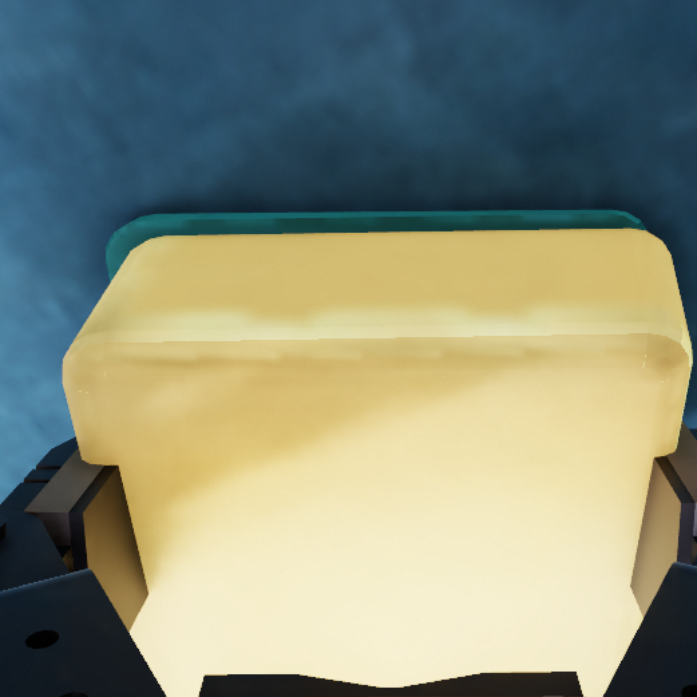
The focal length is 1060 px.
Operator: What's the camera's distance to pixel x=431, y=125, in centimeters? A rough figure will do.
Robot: 13 centimeters from the camera.
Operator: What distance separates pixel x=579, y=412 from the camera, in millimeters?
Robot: 123 millimeters or so.
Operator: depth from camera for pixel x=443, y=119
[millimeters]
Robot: I'd estimate 132 millimeters.
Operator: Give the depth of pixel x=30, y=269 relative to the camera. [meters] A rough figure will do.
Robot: 0.15 meters, roughly.
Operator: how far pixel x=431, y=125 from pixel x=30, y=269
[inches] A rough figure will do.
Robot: I'd say 2 inches.
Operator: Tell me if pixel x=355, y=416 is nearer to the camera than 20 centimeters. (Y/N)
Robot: Y
